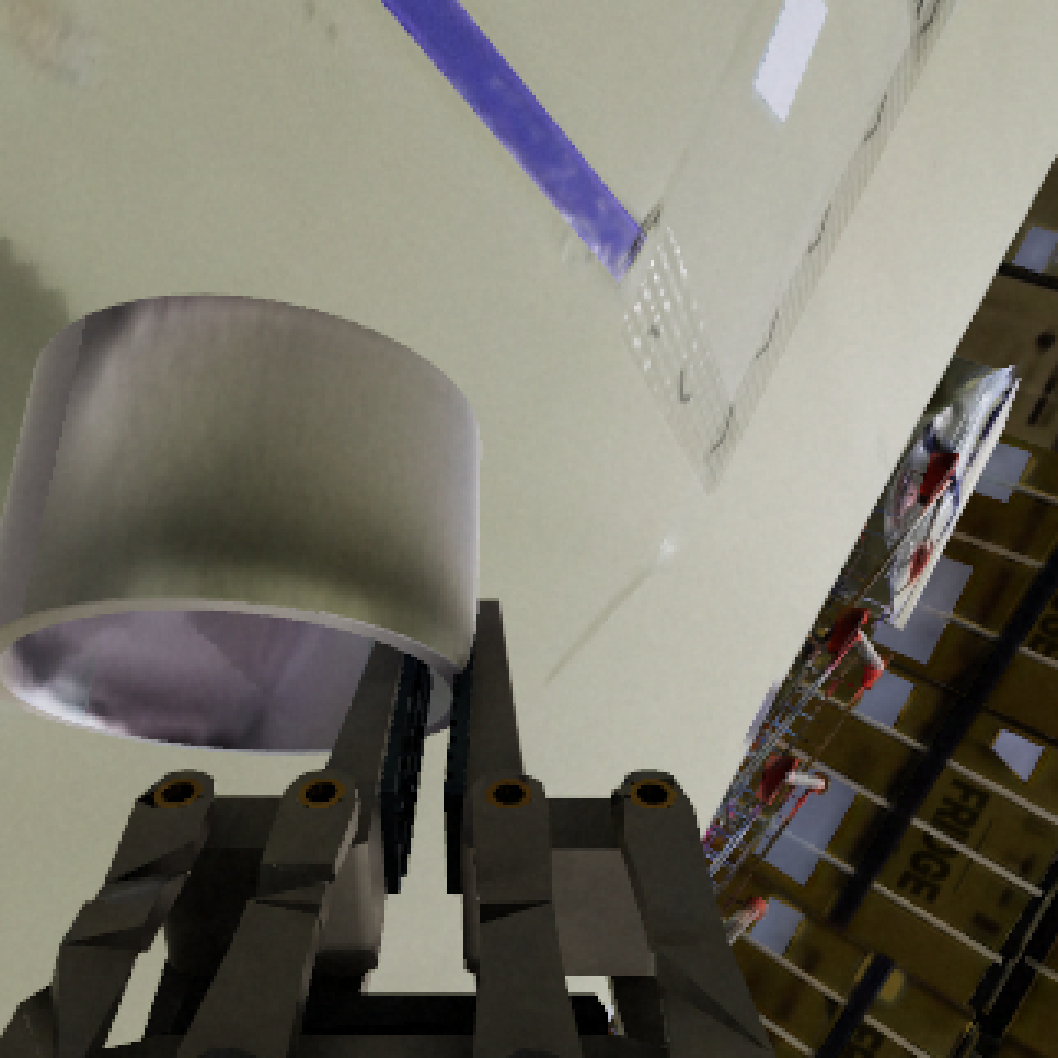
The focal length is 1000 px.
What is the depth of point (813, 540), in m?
1.026
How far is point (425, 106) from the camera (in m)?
0.314
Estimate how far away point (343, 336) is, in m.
0.164
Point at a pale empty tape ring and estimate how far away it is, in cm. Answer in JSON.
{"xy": [156, 487], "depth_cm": 14.7}
